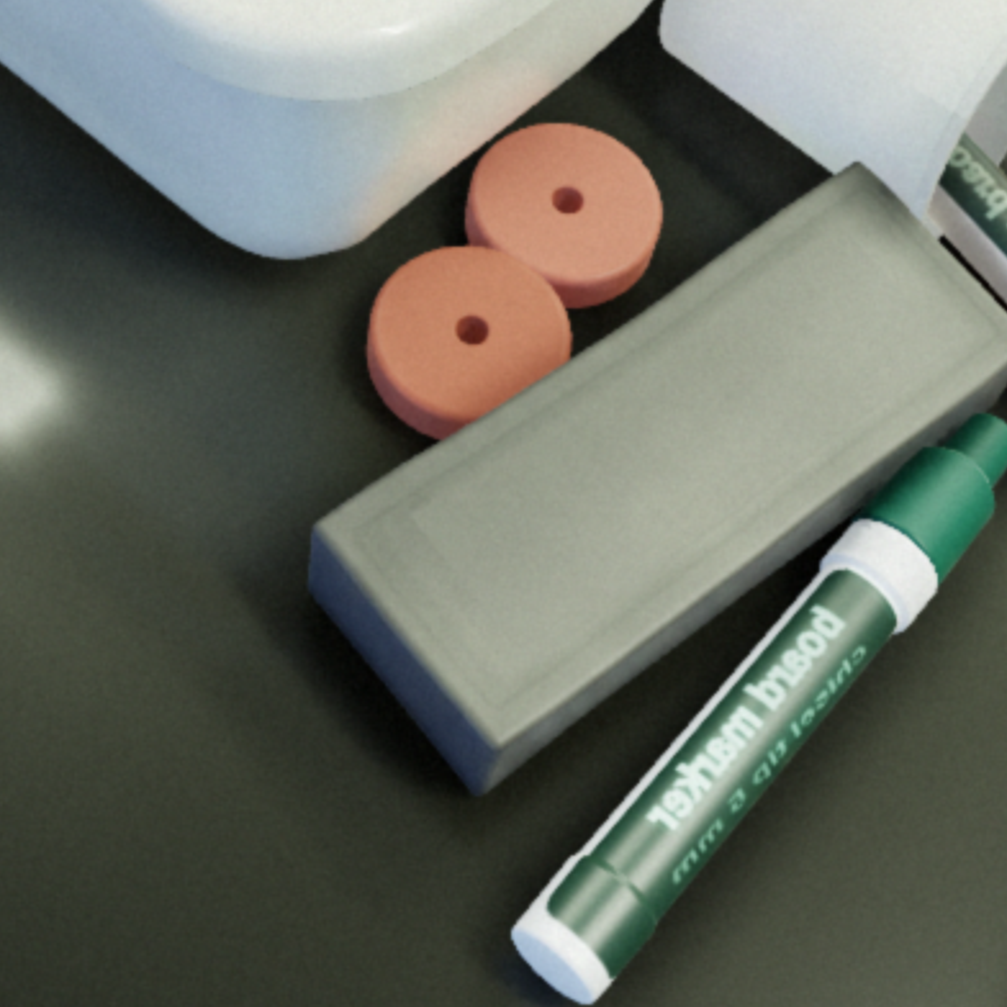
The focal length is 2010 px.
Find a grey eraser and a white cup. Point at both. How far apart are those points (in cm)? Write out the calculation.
Grey eraser: at (823, 350), depth: about 35.5 cm
White cup: at (936, 47), depth: about 36.4 cm
Gap in the image plane: about 5.9 cm
Depth gap = 36.4 - 35.5 = 0.9 cm
Straight-line distance = sqrt(gap in the image plane^2 + depth gap^2) = sqrt(5.9^2 + 0.9^2) = 6.0 cm
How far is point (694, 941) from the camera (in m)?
0.326
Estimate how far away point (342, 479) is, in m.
0.356
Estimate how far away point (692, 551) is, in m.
0.331
